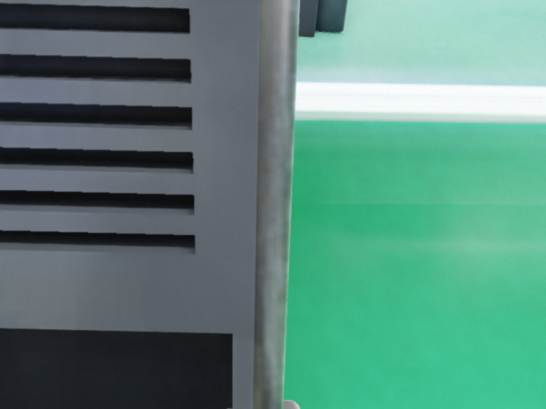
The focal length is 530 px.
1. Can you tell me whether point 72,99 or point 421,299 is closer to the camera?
Point 72,99.
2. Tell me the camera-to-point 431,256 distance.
About 14 in.
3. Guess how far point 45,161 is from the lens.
About 3 in.
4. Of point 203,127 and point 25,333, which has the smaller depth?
Point 203,127.
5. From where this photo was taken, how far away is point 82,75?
About 3 in.
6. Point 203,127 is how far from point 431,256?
About 12 in.
